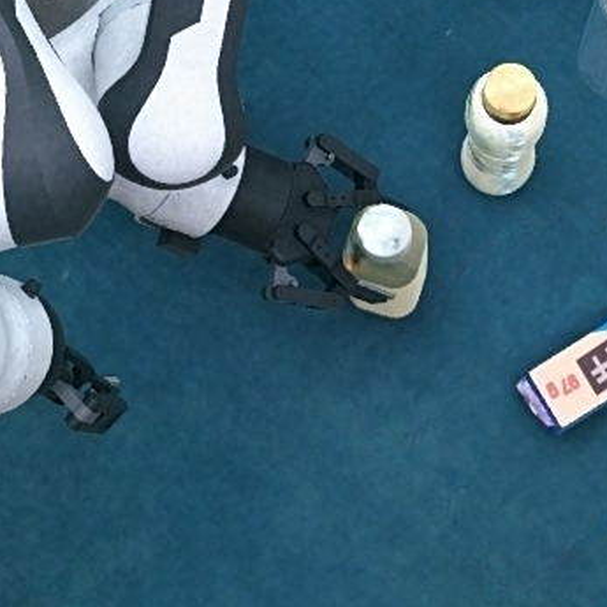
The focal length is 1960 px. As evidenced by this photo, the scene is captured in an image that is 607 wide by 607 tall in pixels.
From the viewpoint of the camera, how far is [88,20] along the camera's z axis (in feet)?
4.505

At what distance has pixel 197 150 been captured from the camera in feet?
4.245

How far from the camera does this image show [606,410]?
5.400 ft

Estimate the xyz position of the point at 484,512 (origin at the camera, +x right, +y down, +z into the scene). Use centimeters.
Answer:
(15.0, 17.4, 163.2)

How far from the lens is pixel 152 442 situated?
1.653m

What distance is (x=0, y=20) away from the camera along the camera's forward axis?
1.062 m

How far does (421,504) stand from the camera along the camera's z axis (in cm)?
163.5

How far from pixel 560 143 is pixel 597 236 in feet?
0.291

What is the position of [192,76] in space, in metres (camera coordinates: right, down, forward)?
(-0.072, -0.147, 1.271)

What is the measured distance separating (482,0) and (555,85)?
0.100 m

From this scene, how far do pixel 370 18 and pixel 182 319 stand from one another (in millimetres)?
315

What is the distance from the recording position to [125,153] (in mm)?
1295

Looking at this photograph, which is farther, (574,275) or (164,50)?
(574,275)

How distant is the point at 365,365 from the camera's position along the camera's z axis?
65.38 inches

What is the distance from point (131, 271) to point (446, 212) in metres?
0.275

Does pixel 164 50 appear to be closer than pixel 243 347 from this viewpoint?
Yes
